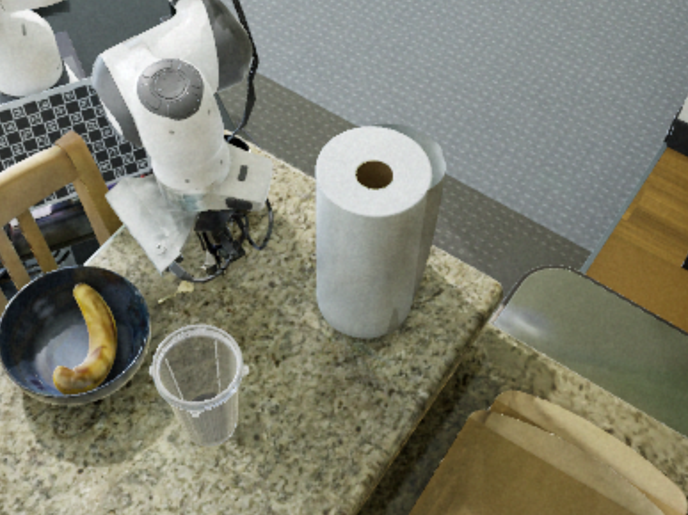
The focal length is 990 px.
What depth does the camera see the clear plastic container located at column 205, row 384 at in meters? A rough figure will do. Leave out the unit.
1.2
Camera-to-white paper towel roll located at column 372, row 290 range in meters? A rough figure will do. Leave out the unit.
1.2
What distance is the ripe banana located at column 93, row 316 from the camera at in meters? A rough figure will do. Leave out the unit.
1.3
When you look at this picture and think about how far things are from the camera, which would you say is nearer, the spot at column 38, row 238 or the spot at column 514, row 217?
spot at column 38, row 238
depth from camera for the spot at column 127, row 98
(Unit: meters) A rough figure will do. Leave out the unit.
1.1
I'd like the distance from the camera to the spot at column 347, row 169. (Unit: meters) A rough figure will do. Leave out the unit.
1.1
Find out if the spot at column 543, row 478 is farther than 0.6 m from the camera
Yes
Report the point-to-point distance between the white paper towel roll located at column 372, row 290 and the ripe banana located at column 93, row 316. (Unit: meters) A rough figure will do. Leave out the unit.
0.4
